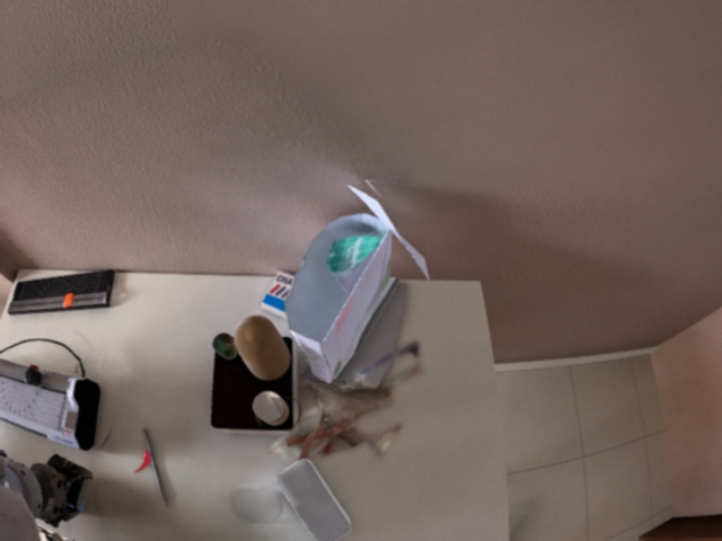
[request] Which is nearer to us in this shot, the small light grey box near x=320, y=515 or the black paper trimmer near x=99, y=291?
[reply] the small light grey box
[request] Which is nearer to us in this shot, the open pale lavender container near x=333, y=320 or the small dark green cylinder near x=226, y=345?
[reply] the small dark green cylinder
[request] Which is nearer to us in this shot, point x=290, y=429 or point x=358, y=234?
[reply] point x=290, y=429
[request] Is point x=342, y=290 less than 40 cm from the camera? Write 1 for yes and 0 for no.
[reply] 0
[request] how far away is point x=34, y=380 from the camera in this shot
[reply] approximately 42.9 cm
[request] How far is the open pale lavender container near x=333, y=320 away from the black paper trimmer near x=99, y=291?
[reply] approximately 53.6 cm
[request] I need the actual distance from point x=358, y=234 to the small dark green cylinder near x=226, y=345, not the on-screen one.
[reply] approximately 27.0 cm
